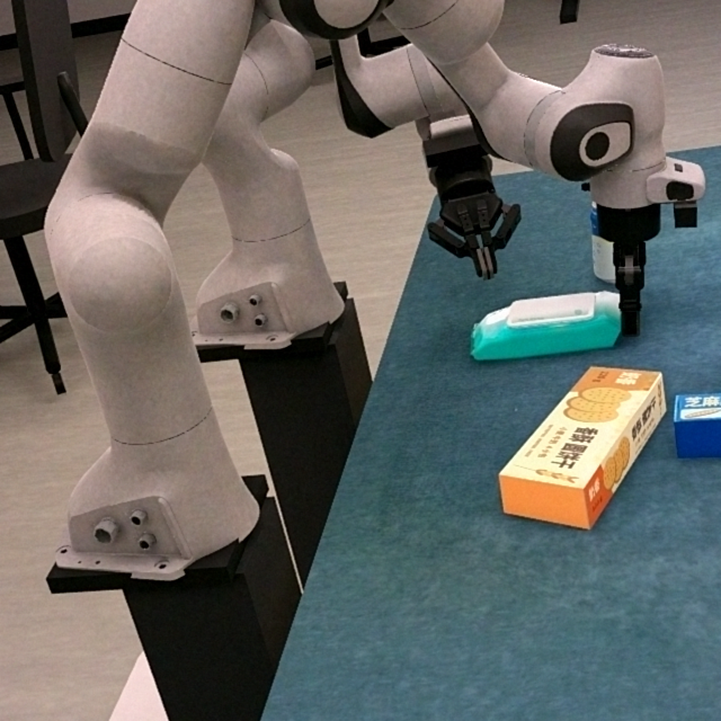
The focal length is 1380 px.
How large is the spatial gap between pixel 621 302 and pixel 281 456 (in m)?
0.572

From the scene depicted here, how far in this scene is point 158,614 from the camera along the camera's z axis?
1474mm

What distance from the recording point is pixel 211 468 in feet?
4.667

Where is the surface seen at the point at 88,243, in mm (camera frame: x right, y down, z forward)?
(-243, -104, 1235)

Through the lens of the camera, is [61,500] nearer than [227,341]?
No

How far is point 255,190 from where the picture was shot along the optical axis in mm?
1780

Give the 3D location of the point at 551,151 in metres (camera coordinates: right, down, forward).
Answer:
(0.208, -0.227, 1.504)

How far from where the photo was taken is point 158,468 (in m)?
1.399

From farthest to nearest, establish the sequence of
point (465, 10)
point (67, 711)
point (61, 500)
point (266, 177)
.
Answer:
point (61, 500), point (67, 711), point (266, 177), point (465, 10)

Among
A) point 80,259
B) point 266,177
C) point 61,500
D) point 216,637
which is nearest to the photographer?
point 80,259

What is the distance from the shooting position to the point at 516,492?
1394 mm

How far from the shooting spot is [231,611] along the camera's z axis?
1.454 meters

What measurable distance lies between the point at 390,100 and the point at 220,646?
0.741 meters

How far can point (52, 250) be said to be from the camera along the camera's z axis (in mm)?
1303

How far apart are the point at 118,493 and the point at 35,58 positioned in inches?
85.09

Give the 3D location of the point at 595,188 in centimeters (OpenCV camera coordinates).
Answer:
(27.3, -20.0, 160.9)

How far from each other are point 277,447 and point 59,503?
52.07 inches

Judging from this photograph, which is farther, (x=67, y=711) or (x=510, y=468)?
(x=67, y=711)

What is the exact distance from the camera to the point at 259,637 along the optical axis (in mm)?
1465

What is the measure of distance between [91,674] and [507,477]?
1.405m

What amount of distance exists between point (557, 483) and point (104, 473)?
1.529 feet

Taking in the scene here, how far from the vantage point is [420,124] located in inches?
74.04

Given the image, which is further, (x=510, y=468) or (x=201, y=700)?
(x=201, y=700)
